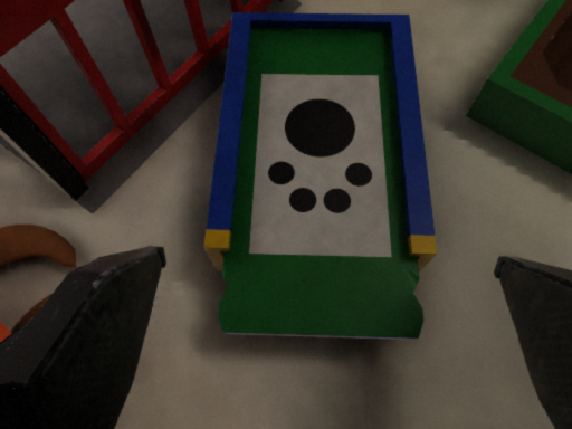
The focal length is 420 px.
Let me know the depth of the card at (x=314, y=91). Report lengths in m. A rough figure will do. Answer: ~0.16 m
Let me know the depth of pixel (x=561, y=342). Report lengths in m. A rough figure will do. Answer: ~0.08 m
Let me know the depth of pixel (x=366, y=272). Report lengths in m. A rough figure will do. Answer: ~0.13 m
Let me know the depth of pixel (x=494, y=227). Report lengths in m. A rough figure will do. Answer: ~0.16 m
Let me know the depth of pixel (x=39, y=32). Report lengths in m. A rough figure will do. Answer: ~0.20 m
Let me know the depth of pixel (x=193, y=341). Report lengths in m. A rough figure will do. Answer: ~0.14 m
